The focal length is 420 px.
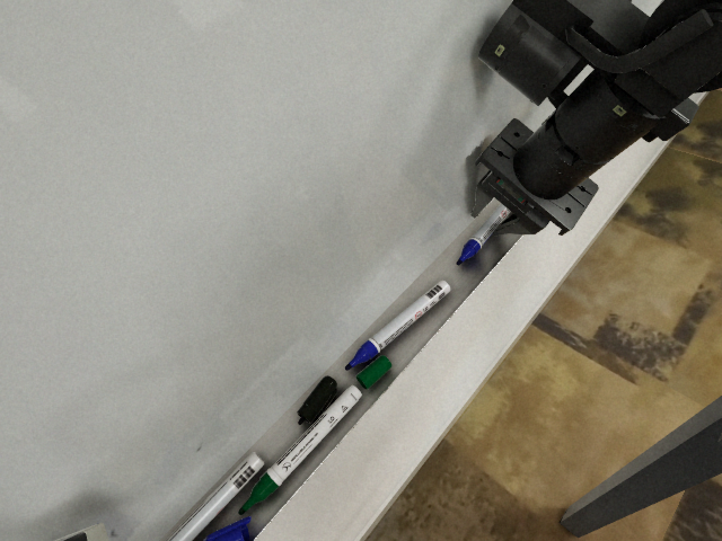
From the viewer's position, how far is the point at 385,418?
0.69 meters

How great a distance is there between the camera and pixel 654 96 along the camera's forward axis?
0.24 meters

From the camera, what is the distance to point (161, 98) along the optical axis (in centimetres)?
16.8

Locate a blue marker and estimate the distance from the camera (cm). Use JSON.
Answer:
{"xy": [486, 227], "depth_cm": 45.4}

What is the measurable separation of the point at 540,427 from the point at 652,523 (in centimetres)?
29.0

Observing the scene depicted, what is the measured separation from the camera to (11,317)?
0.17m

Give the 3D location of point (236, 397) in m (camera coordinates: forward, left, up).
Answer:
(0.303, 0.090, -0.092)

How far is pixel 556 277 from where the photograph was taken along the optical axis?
4.227 feet

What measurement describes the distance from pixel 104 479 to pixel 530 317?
1199 mm

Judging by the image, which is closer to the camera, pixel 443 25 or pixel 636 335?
pixel 443 25

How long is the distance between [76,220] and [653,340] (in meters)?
1.43

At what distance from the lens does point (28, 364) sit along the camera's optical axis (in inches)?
7.08

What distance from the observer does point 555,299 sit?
1.34 metres

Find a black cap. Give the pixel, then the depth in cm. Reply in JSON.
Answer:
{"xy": [314, 399], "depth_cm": 36.0}

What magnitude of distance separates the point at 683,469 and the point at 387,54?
1.929ft

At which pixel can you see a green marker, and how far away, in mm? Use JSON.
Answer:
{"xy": [278, 477], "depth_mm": 328}

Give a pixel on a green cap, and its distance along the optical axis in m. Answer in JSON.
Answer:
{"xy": [378, 365], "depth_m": 0.372}

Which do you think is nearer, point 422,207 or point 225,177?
point 225,177

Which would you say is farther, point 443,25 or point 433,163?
point 433,163

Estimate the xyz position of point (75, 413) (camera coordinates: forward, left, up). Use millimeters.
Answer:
(209, 142, -71)

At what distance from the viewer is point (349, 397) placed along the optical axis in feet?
1.18
